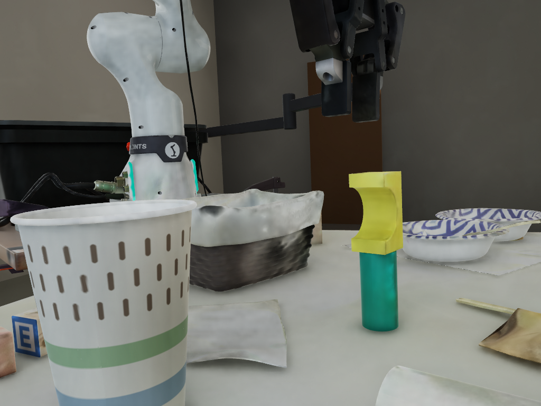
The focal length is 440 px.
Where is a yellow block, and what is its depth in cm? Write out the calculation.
Location: (377, 214)
Endpoints: (374, 171), (377, 254)
Size in the image = √((377 - 374)² + (254 - 171)²) = 83 px
True size ≈ 6.1 cm
Distance = focal length · true size / size in the image = 440 · 6.1 / 83 = 32.3 cm
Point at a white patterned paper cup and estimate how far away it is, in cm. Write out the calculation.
Location: (133, 338)
Endpoints: (35, 302), (188, 302)
Size in the image = 188 - 35 = 153 px
True size ≈ 7.0 cm
Distance = focal length · true size / size in the image = 440 · 7.0 / 153 = 20.1 cm
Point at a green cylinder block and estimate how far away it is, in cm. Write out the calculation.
Location: (374, 317)
Endpoints: (378, 254), (380, 331)
Size in the image = √((380 - 378)² + (331 - 254)²) = 77 px
True size ≈ 5.9 cm
Distance = focal length · true size / size in the image = 440 · 5.9 / 77 = 33.7 cm
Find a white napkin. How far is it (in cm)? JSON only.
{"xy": [269, 340], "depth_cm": 32.8}
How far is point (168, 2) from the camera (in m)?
0.850
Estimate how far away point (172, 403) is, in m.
0.221
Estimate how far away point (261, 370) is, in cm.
28.5
